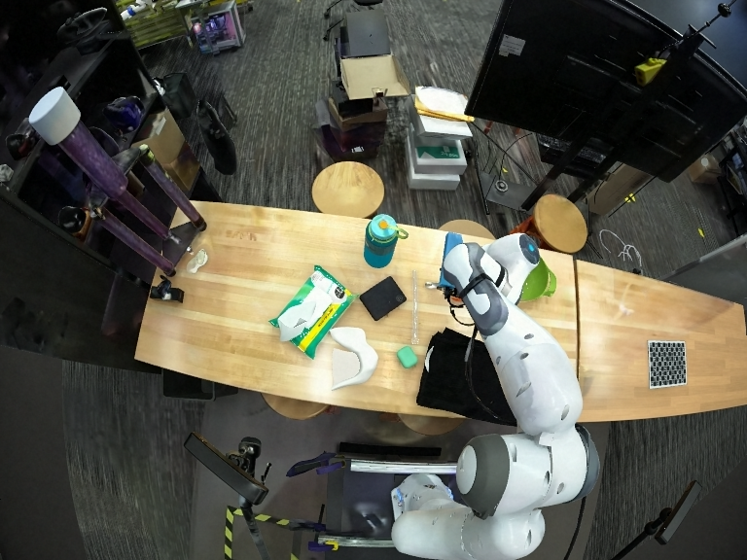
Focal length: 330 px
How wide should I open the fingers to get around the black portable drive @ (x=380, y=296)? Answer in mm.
119 millimeters
